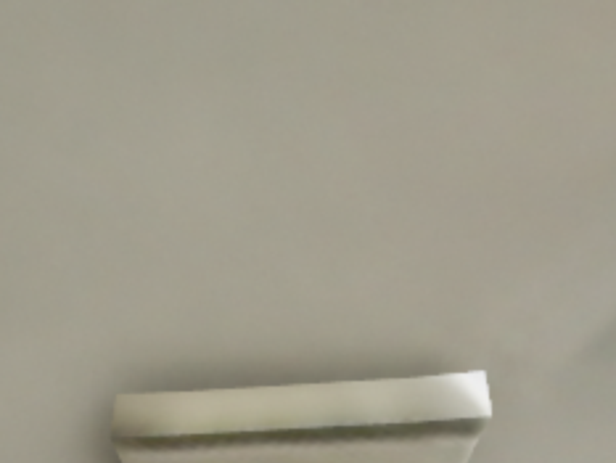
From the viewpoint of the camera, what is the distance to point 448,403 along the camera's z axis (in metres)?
0.119

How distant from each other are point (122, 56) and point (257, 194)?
0.94 inches

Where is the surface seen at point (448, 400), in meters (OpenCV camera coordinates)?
(0.021, 0.026, 0.119)

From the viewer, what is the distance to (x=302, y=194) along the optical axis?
98mm

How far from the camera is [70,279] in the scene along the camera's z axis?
0.365 ft

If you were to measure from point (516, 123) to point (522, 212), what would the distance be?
0.015 meters

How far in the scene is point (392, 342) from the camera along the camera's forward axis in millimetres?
121

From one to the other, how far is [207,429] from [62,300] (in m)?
0.030

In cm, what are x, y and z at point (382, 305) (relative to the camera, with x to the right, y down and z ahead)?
(1.1, 1.1, 11.4)

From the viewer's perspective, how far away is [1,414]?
0.141 m

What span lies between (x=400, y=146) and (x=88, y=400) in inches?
3.07

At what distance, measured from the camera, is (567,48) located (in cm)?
8.3

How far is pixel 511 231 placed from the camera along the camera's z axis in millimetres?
103

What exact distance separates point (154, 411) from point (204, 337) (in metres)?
0.015

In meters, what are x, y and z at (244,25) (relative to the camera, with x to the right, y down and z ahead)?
(-0.006, -0.020, 0.081)

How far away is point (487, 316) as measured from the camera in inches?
4.56

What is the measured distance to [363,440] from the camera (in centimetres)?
12.2
